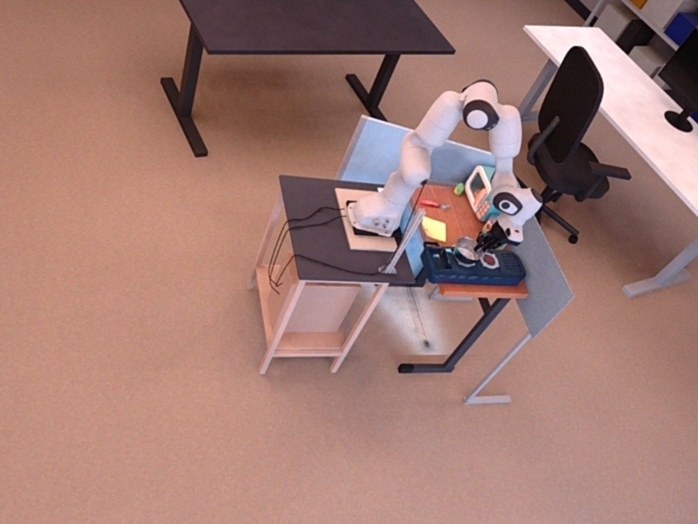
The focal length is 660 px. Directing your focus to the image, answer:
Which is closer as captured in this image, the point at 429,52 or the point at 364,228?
the point at 364,228

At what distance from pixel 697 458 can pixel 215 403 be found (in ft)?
8.147

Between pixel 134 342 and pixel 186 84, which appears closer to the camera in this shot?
pixel 134 342

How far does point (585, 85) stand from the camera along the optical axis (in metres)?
3.386

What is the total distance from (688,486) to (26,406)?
120.44 inches

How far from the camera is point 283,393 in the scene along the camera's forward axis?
2867mm

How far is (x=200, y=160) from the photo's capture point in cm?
361.4

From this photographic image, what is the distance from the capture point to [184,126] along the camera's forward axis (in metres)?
3.691

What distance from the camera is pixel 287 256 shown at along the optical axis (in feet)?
8.780

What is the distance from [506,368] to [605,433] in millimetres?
581

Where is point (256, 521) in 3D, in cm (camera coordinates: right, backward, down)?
(-35.1, -248.6, 97.9)

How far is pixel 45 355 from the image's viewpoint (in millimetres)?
2632

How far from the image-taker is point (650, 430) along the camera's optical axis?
11.220 ft

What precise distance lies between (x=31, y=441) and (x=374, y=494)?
133.3cm

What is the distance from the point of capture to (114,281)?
2.951 m

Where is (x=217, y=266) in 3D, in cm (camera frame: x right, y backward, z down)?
(-63.8, -319.1, 2.0)

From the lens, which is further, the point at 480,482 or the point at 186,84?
the point at 186,84

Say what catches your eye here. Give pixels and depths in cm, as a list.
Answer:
- yellow folded cloth (432, 227): 275.5 cm
